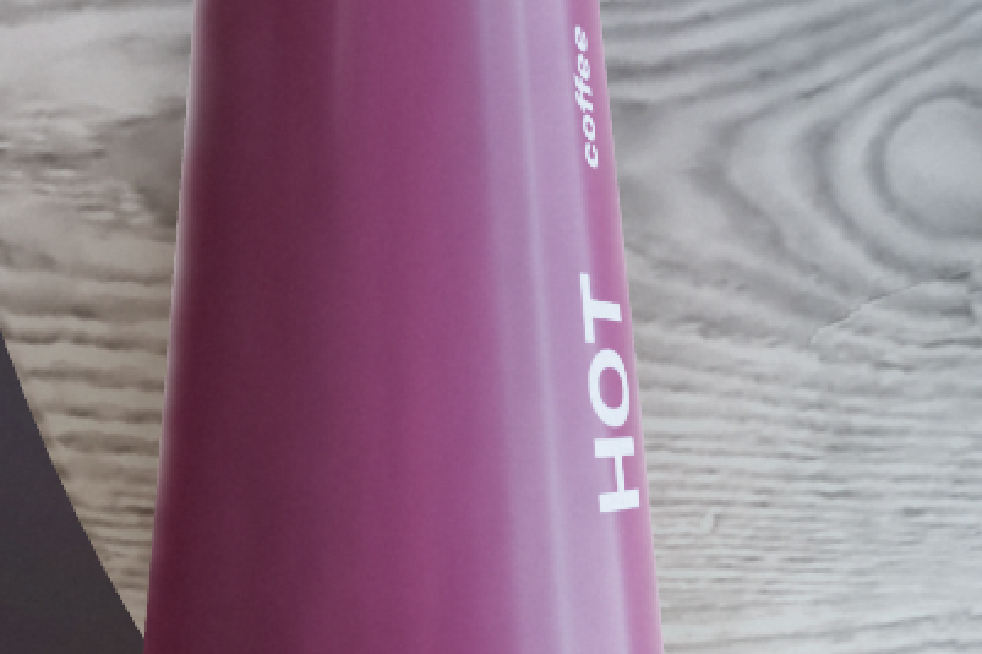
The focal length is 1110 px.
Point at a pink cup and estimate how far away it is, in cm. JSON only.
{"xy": [505, 571], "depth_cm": 13.8}
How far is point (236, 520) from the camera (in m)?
0.144
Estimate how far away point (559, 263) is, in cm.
14.6
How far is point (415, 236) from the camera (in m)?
0.141
